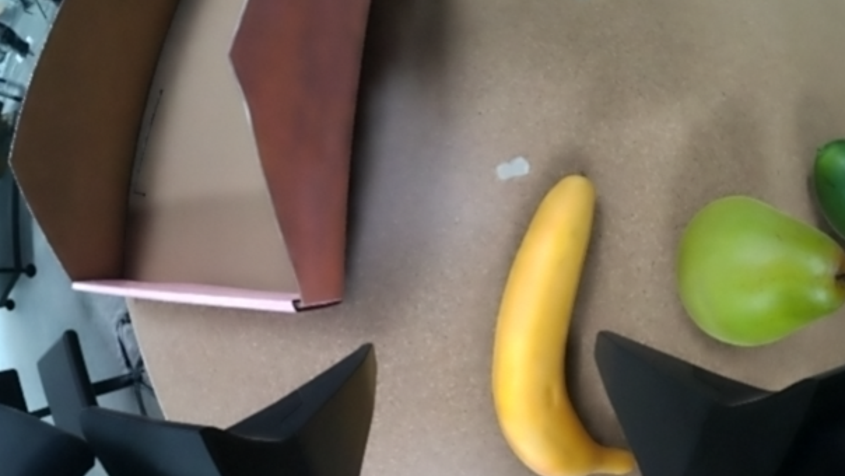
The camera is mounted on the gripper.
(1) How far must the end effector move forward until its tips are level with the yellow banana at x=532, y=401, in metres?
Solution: 0.032 metres.
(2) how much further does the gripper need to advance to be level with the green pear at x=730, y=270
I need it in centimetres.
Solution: Roughly 2.6 centimetres ahead of the tips.
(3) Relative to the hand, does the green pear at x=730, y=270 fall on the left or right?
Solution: Right.
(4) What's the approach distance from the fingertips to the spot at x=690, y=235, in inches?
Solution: Something like 2.1 inches.
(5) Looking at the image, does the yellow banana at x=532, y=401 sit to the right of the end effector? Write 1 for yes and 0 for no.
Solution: 1
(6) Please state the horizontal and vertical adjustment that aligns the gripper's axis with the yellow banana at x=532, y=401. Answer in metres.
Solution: The in-plane displacement from the gripper axis to the yellow banana at x=532, y=401 amounts to 0.023 metres to the right and 0.042 metres down.
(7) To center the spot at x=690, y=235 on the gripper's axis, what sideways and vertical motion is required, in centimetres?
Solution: In gripper coordinates, pointing the fingers straight at the spot at x=690, y=235 calls for a shift of 10.0 centimetres to the right and 2.6 centimetres up.
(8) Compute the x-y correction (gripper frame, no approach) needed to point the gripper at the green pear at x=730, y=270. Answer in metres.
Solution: It's 0.105 metres to the right and 0.018 metres up in the gripper's frame.
